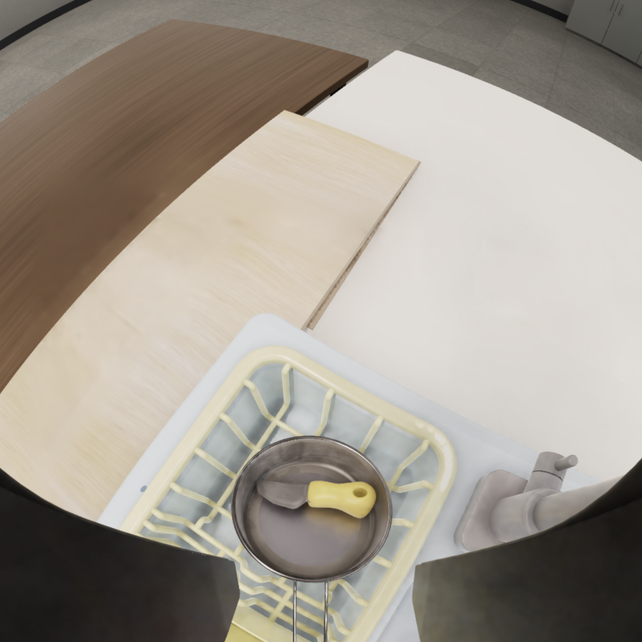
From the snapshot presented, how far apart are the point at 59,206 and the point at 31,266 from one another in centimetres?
10.5

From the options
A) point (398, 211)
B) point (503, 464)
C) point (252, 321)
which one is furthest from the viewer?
point (398, 211)

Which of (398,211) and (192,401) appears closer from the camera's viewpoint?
(192,401)

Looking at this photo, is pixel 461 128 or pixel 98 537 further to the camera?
pixel 461 128

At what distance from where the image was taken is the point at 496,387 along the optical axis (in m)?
0.358

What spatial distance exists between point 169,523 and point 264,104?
610mm

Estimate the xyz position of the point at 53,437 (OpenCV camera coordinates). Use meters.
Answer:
(-0.244, 0.108, 0.309)

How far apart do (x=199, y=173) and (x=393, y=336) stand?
1.125ft

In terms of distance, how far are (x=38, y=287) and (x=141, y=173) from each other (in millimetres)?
215

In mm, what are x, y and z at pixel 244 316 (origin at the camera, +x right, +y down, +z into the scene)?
(-71, -4, 375)

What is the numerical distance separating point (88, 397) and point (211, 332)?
0.438 ft

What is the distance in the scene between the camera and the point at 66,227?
1.527 feet

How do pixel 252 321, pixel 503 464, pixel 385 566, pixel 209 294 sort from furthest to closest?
pixel 209 294 > pixel 252 321 > pixel 503 464 > pixel 385 566

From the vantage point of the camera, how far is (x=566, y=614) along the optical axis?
0.074 feet

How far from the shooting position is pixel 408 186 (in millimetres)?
484

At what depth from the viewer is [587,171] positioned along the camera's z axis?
1.747ft

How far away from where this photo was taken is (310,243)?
419 mm

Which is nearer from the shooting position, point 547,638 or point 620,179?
point 547,638

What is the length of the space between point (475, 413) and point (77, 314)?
400mm

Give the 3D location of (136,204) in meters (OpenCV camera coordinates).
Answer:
(-0.244, -0.149, 0.485)

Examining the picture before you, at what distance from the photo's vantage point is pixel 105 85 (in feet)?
2.147

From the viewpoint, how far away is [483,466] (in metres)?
0.226

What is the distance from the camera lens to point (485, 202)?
1.567ft
